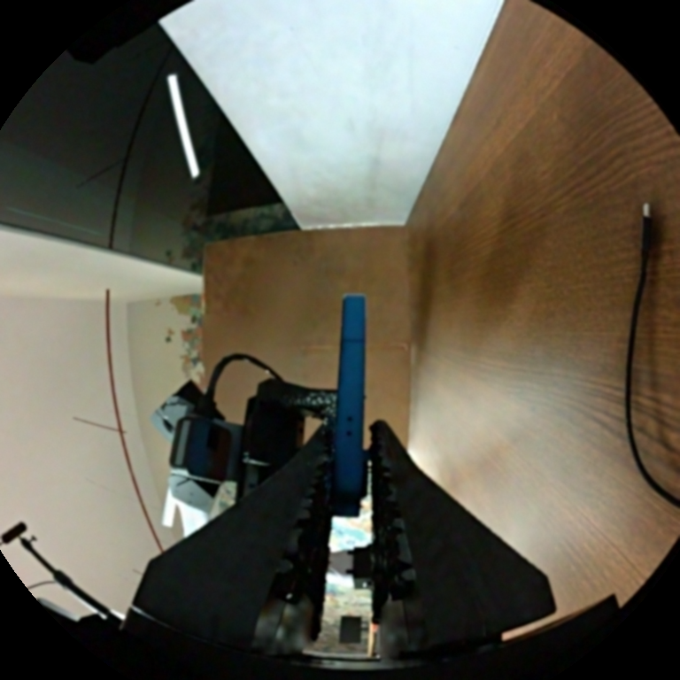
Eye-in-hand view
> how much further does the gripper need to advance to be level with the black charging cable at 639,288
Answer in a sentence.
I'd say 0.030 metres.
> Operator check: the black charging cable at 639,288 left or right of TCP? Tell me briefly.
Right!
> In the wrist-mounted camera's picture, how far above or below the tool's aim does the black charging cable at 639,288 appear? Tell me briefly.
Approximately 0.060 metres up.
